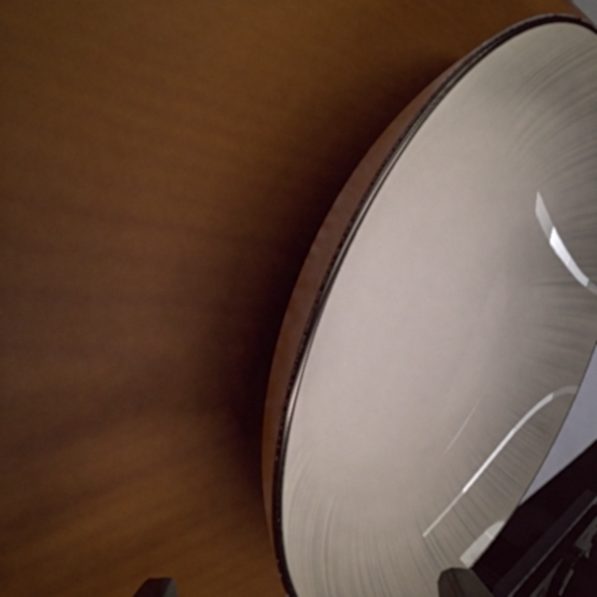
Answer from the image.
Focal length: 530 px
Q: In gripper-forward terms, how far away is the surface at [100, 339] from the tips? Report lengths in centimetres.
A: 2.2
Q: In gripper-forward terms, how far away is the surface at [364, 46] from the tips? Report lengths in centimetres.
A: 6.9
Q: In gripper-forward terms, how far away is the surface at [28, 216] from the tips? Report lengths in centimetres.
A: 1.7
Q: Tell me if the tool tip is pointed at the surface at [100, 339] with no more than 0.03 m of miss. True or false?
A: false
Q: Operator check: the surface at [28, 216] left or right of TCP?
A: left
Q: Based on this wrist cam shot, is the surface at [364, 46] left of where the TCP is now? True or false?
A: false
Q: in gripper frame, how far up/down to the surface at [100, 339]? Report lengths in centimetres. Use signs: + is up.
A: 4.0
